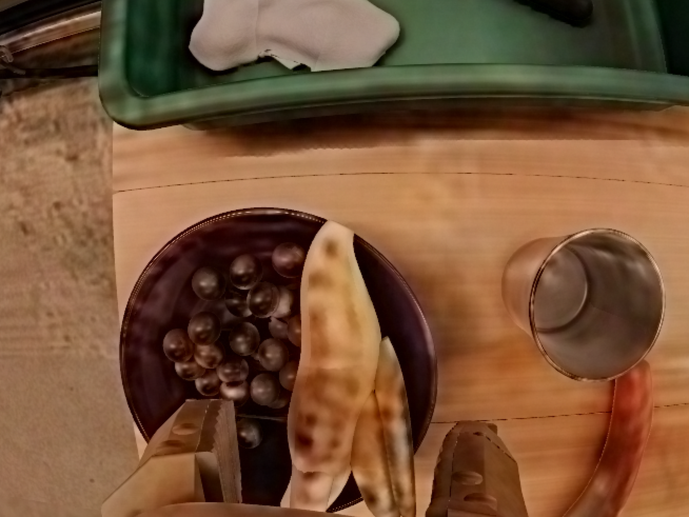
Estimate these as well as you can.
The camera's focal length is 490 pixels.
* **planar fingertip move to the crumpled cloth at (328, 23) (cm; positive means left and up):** 1.5, 19.7
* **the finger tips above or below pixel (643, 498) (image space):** above
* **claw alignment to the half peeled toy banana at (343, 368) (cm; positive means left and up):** 0.2, 2.3
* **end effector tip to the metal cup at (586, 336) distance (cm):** 15.5
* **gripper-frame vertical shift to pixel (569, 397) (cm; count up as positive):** -2.5
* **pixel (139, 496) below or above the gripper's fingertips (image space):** below
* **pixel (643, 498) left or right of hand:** right
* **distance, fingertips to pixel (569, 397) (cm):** 17.9
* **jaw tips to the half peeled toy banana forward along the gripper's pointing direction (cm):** 1.6
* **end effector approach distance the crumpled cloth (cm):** 8.4
